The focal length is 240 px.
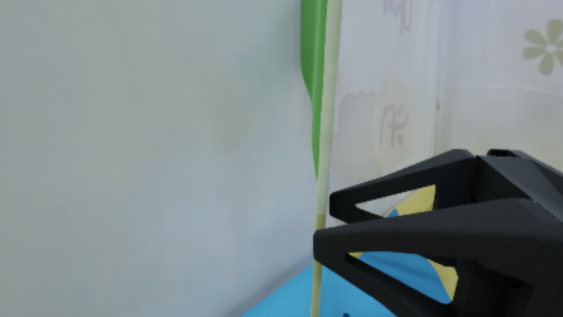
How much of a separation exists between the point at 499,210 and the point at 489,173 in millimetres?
39

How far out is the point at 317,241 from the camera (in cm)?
10.1

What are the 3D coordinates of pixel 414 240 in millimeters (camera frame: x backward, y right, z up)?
(-75, 48, -29)

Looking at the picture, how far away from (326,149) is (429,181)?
58 mm

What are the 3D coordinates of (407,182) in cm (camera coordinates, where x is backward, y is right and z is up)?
(-11.6, 7.0, -1.3)

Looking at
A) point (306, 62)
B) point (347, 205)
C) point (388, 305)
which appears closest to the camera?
point (388, 305)

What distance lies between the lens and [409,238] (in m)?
0.076

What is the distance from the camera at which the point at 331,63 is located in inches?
3.82

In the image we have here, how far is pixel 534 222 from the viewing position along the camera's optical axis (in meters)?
0.054

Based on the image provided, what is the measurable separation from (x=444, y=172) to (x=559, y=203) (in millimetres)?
44

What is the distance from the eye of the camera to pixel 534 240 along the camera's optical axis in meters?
0.051

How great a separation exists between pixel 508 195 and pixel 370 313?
17.6 centimetres

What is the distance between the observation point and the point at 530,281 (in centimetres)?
5.4

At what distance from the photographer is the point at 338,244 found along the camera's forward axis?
3.74 inches

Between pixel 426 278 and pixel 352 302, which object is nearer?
pixel 352 302

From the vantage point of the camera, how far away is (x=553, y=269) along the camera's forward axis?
50mm

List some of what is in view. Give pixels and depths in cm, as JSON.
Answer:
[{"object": "green flag", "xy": [320, 62], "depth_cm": 12.1}]

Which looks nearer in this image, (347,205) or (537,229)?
(537,229)
